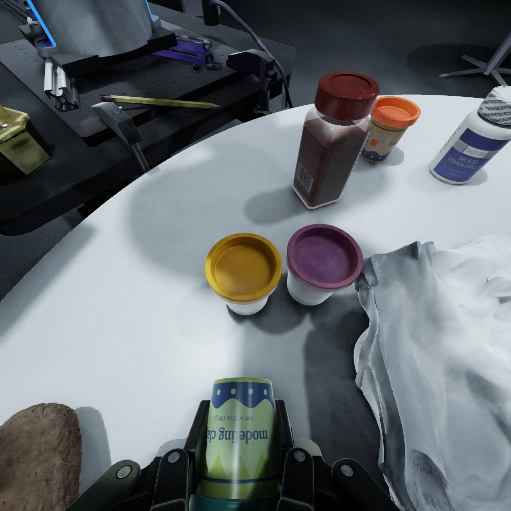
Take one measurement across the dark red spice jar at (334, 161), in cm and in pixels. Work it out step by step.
Physical span ≈ 5.4 cm
Opposite edges: (297, 154), (355, 165)
Apparent span = √((355 - 297)² + (165 - 154)²) = 59 px
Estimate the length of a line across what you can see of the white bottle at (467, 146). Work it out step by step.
Physical span ≈ 4.7 cm
Opposite edges: (452, 134), (487, 162)
Apparent span = √((487 - 452)² + (162 - 134)²) = 45 px
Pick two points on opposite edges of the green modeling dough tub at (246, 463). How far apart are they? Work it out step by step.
Physical span ≈ 3.9 cm
Opposite edges: (204, 438), (276, 438)
Apparent span = 276 - 204 = 72 px
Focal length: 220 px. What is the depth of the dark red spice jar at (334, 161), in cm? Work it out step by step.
Depth = focal length × physical span / apparent span = 220 × 5.4 / 59 = 20.1 cm
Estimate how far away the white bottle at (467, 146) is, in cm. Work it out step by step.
Depth = focal length × physical span / apparent span = 220 × 4.7 / 45 = 23.0 cm
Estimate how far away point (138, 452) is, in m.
0.14
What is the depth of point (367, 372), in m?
0.14
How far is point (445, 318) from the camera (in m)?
0.15
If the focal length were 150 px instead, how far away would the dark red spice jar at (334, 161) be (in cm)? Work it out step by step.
Depth = focal length × physical span / apparent span = 150 × 5.4 / 59 = 13.7 cm
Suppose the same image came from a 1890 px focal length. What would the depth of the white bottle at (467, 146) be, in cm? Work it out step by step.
Depth = focal length × physical span / apparent span = 1890 × 4.7 / 45 = 197.4 cm
